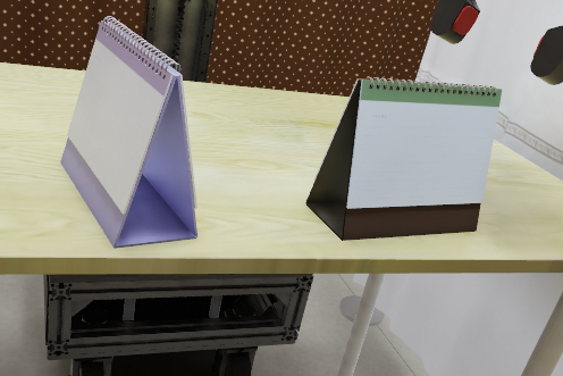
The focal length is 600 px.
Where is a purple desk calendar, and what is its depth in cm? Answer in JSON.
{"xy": [114, 123], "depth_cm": 57.6}
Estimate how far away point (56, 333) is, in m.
1.106
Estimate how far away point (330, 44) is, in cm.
244.7
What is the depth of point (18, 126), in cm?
76.5
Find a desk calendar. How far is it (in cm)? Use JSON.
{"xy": [369, 166], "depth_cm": 62.7}
